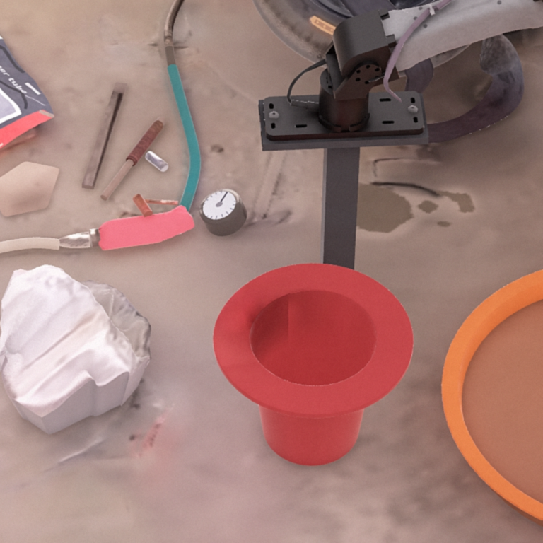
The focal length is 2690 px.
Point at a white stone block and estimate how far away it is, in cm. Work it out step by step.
Location: (89, 353)
Edges: (1, 333), (140, 380)
Span in pixels = √((140 − 1)² + (380 − 333)²) = 147 px
Actual span ≈ 19.2 cm
Depth = focal length × actual span / span in pixels = 2690 × 19.2 / 147 = 351.3 cm
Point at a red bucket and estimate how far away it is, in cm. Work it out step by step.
Location: (335, 333)
Edges: (260, 415), (362, 273)
Span in pixels = √((362 − 260)² + (415 − 273)²) = 175 px
Actual span ≈ 22.3 cm
Depth = focal length × actual span / span in pixels = 2690 × 22.3 / 175 = 342.8 cm
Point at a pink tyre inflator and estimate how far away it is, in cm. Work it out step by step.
Location: (136, 226)
Edges: (101, 224), (188, 212)
Span in pixels = √((188 − 101)² + (224 − 212)²) = 88 px
Actual span ≈ 12.2 cm
Depth = focal length × actual span / span in pixels = 2690 × 12.2 / 88 = 372.9 cm
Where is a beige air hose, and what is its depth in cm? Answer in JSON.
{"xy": [76, 240], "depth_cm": 371.0}
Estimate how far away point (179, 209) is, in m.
3.736
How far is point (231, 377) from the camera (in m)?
3.325
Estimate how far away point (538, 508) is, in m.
3.345
